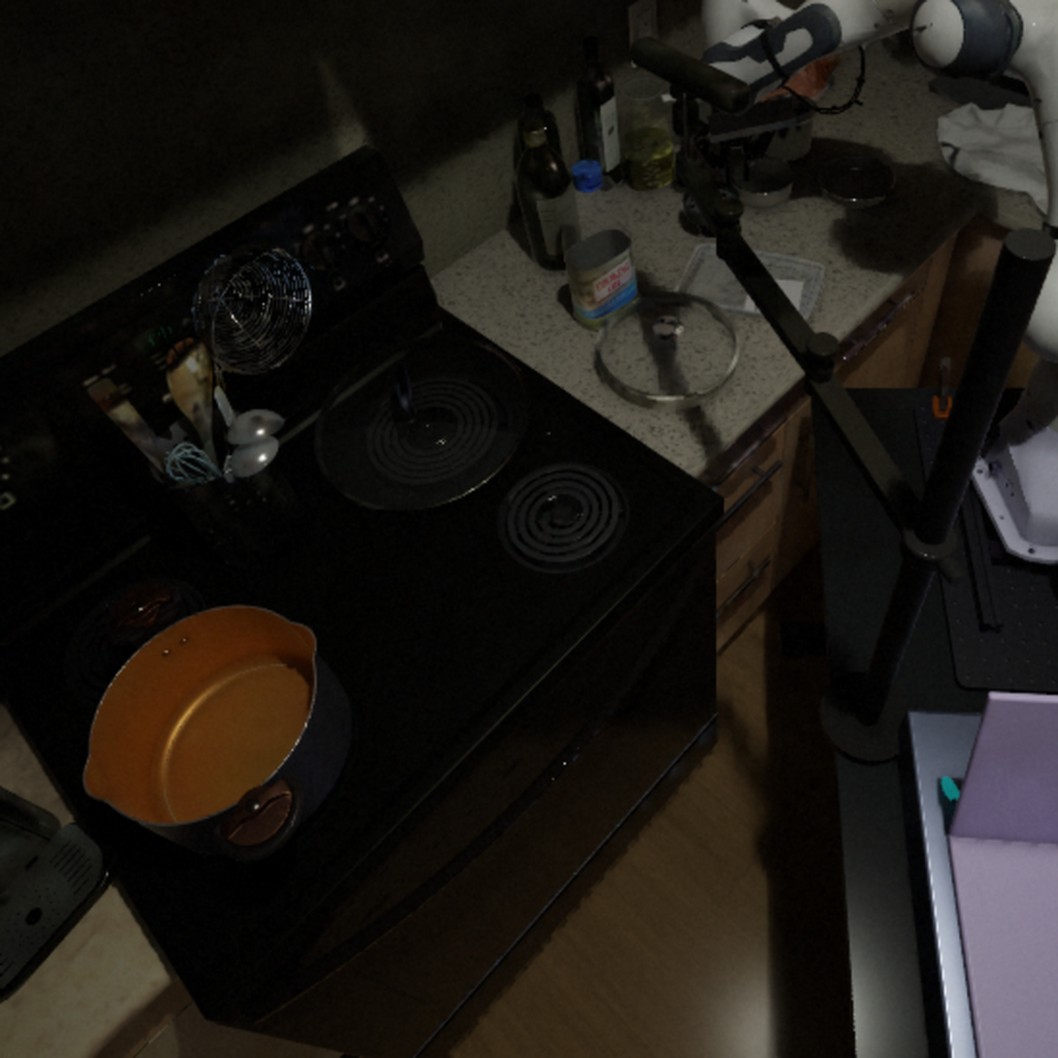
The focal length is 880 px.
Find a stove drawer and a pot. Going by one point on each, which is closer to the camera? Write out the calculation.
Stove drawer: pixel (466, 1018), depth ≈ 147.2 cm
Pot: pixel (259, 707), depth ≈ 100.1 cm
Depths: 100.1 < 147.2
Closer: pot
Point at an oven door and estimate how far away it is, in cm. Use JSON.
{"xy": [404, 977], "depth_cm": 115.9}
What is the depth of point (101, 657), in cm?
110.0
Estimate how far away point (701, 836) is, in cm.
174.1
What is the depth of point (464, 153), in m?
1.442
